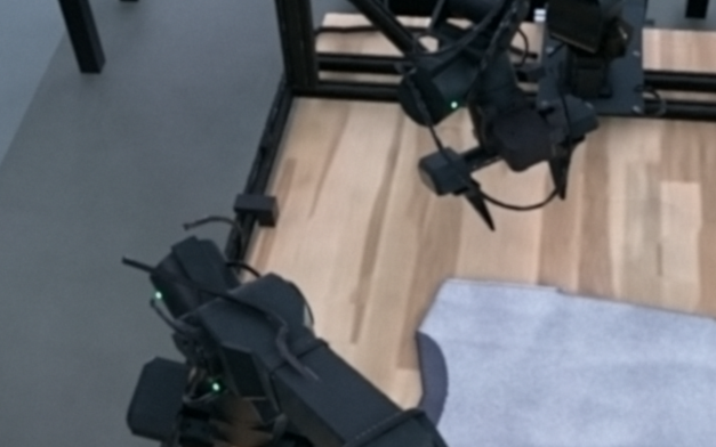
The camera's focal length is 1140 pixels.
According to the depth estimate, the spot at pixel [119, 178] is 2.5 m from the camera.
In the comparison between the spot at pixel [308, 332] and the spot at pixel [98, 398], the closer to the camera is the spot at pixel [308, 332].
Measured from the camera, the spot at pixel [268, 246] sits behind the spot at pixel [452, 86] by 0.2 m.
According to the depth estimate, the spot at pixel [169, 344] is 2.1 m from the camera.
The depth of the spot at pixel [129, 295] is 2.2 m.
